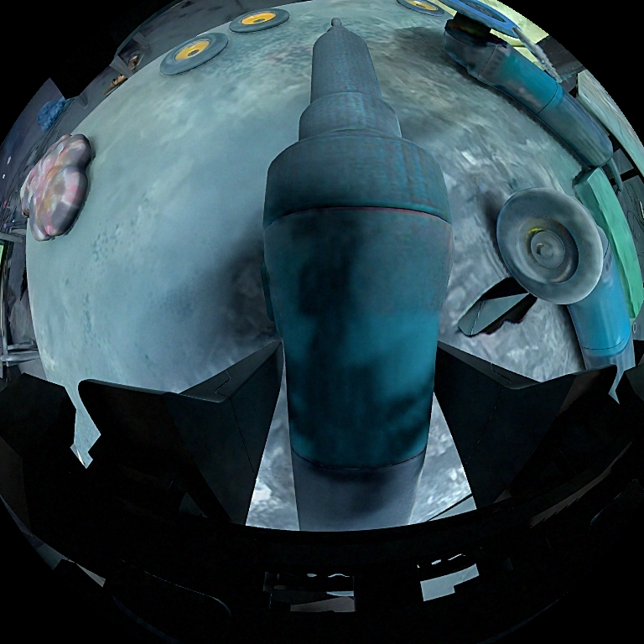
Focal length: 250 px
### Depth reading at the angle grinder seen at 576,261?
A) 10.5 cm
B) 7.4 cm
A) 10.5 cm

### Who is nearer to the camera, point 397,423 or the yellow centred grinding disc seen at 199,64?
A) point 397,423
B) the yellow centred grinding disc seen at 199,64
A) point 397,423

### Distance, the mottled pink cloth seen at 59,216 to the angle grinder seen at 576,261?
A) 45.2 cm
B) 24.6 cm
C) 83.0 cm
A) 45.2 cm

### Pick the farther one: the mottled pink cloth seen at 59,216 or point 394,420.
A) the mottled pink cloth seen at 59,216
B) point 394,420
A) the mottled pink cloth seen at 59,216

